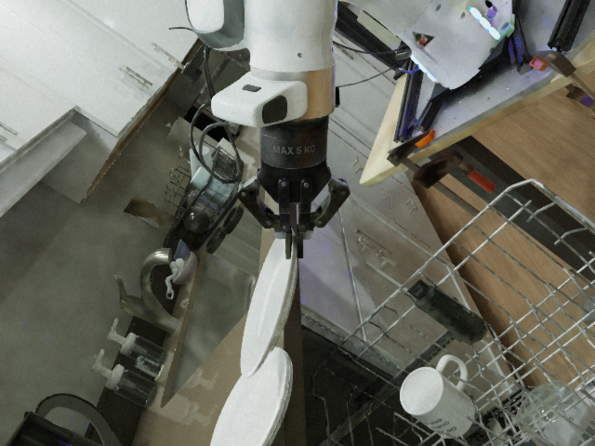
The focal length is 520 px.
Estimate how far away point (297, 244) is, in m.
0.620
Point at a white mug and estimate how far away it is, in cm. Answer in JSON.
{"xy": [429, 404], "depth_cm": 80.9}
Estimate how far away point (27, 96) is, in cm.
152.2
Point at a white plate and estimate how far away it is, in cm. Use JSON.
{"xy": [269, 286], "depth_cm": 72.9}
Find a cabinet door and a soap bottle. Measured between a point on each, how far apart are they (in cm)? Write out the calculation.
Cabinet door: pixel (368, 273), depth ≈ 134.0 cm
Soap bottle: pixel (138, 347), depth ≈ 139.8 cm
Gap across the image ≈ 64.3 cm
Depth gap = 139.8 - 134.0 = 5.8 cm
Straight-line distance = sqrt(gap across the image^2 + depth gap^2) = sqrt(64.3^2 + 5.8^2) = 64.6 cm
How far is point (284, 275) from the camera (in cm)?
65.8
